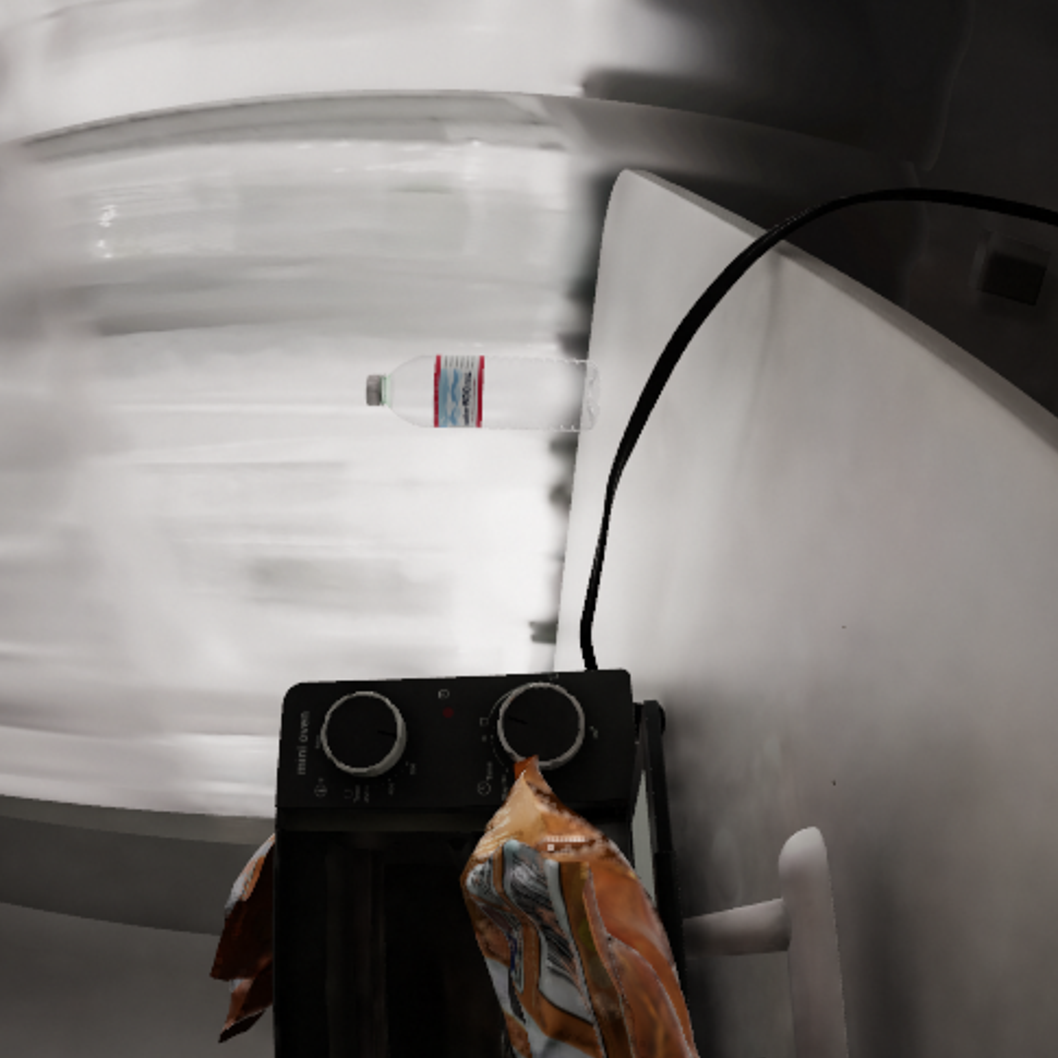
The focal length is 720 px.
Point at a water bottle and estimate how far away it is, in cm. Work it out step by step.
Position in the image: (424, 380)
Edges: (379, 388), (599, 396)
Apparent span = sqrt((599 - 379)^2 + (396 - 388)^2) = 220 px
Actual span ≈ 18.1 cm
Distance = focal length * actual span / apparent span = 720 * 18.1 / 220 = 59.2 cm
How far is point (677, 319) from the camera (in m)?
0.360
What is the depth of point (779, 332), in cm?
23.5
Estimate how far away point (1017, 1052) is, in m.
0.106
